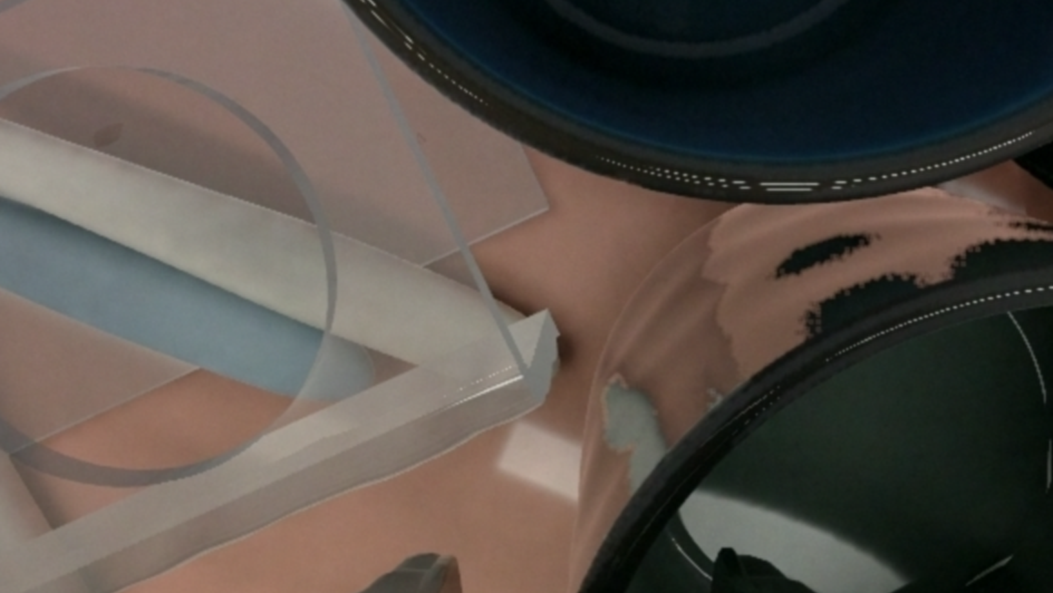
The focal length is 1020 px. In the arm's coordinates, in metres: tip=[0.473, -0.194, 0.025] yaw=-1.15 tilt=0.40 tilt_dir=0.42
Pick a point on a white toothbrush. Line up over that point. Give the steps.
White toothbrush: at (86, 198)
Going straight down, the gripper lands at: (589, 329)
Gap right in the picture ≈ -0.073 m
Gap up in the picture ≈ 0.025 m
Picture right, in the arm's axes = (cos(yaw), sin(yaw)) = (cos(-1.15), sin(-1.15)) = (0.408, -0.913)
Picture up, in the arm's axes = (-sin(yaw), cos(yaw)) = (0.913, 0.408)
Move = gap right · picture right + gap up · picture up = -0.073 · (0.408, -0.913) + 0.025 · (0.913, 0.408) = (-0.007, 0.077) m
Goal = tip + move = (0.473, -0.194) + (-0.007, 0.077) = (0.466, -0.117) m
Length of the move = √((-0.007)² + 0.077²) = 0.077 m
Lined up before the move (within 0.02 m)? 0.077 ≥ 0.02, so no
